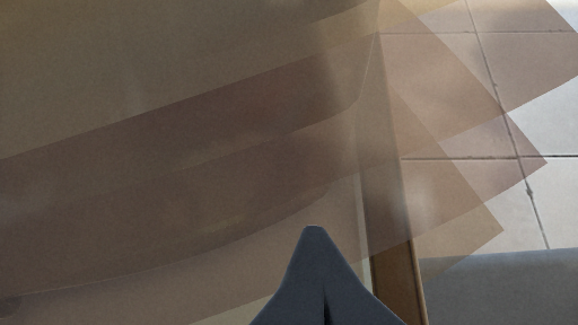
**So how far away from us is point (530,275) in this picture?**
29.7 inches

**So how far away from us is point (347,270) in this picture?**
3.7 inches

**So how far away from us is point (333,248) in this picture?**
4.1 inches

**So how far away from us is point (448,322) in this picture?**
28.2 inches

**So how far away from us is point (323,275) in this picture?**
3.6 inches

